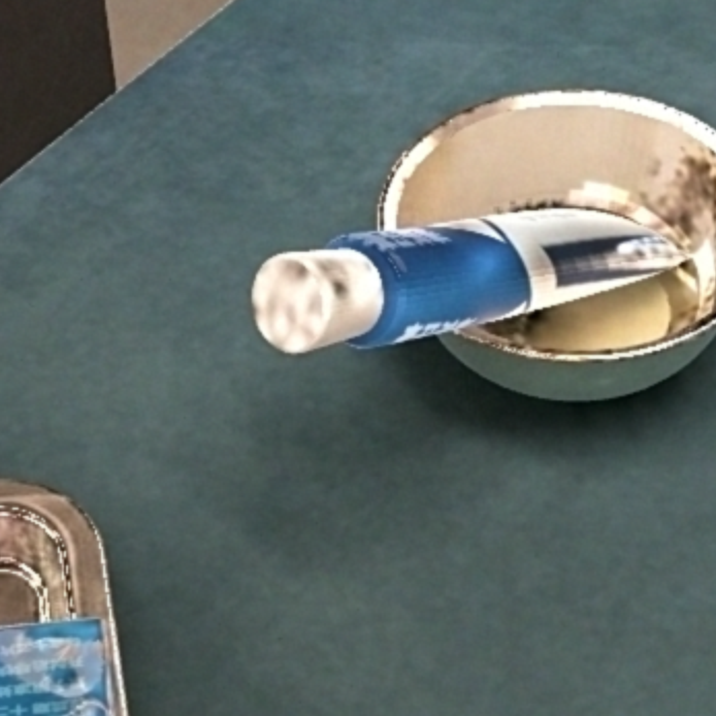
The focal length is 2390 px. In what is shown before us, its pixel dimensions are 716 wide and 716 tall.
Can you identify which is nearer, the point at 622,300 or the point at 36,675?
the point at 36,675

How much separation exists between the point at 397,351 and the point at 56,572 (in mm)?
147

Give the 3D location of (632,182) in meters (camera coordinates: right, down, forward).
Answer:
(0.095, -0.061, 0.829)

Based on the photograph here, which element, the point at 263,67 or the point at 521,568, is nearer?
the point at 521,568

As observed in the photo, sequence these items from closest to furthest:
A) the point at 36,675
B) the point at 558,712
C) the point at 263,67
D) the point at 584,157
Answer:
1. the point at 36,675
2. the point at 558,712
3. the point at 584,157
4. the point at 263,67

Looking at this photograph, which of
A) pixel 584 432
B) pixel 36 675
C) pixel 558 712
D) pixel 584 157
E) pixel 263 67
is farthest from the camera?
pixel 263 67

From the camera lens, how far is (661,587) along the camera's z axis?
72.9 cm

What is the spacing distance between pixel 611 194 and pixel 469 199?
0.050 metres

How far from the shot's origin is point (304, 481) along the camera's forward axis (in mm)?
762

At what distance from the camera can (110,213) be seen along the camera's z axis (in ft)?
2.794

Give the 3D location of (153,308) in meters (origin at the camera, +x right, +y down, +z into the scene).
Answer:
(-0.070, -0.017, 0.818)

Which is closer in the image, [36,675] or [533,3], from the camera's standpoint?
[36,675]

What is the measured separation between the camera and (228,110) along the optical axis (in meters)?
0.889

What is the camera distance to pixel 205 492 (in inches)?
29.93

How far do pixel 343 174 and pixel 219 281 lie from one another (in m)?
0.069

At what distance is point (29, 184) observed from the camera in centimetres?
86.4

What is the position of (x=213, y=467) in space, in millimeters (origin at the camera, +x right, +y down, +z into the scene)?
(-46, 35, 767)

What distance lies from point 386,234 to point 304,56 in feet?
0.717

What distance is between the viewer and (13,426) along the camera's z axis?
0.782 meters

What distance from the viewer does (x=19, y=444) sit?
77.6cm

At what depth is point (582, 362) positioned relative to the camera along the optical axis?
73.4cm

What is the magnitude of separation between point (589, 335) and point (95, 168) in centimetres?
19.6

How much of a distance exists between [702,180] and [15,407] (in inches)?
9.55
